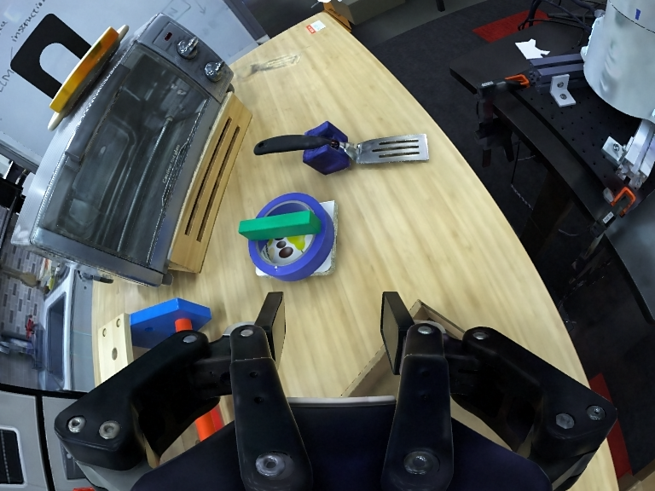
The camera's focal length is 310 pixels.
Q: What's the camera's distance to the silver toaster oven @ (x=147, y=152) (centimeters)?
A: The camera is 34.7 cm from the silver toaster oven @ (x=147, y=152).
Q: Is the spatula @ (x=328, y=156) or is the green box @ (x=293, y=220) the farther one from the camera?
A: The spatula, it's more distant.
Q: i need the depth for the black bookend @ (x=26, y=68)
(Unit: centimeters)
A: 28.6 cm, roughly.
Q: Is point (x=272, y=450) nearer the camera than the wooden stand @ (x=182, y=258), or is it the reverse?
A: Going with point (x=272, y=450).
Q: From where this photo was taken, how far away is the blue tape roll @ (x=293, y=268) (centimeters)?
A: Depth: 33.0 cm.
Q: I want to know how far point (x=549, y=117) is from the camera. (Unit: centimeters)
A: Roughly 37.8 cm from the viewpoint.
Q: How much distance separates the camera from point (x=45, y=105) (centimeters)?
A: The depth is 75.0 cm.
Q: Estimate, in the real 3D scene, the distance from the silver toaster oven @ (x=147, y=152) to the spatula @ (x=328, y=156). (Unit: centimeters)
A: About 23.7 cm, straight-line.
